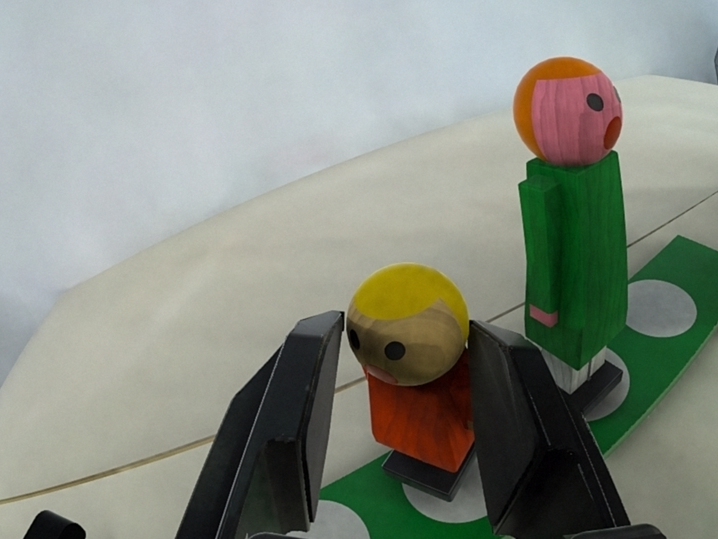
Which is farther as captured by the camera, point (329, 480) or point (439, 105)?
point (439, 105)

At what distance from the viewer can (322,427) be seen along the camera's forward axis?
69mm

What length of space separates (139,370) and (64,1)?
50.9 cm

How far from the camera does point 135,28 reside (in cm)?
40.6

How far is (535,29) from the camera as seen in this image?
0.553m

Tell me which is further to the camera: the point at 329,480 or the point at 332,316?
the point at 329,480

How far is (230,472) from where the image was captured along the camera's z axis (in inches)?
2.00

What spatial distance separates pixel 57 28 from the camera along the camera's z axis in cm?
36.4

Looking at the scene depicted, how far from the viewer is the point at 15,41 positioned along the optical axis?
1.135ft

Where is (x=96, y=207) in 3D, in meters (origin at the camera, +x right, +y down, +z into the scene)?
(-0.382, -0.092, 0.488)

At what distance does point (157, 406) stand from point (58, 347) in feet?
0.804

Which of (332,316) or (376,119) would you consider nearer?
(332,316)

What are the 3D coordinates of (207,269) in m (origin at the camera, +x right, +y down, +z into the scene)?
(-0.153, -0.001, 0.383)

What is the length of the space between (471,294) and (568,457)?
0.179 metres

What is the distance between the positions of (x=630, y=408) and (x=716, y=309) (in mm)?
78

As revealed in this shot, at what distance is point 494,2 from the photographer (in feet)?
1.698

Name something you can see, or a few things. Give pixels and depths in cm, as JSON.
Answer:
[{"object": "red doll", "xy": [431, 385], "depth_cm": 9.5}, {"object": "green doll", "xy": [579, 111], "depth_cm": 7.8}]

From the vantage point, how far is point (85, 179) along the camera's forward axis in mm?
467
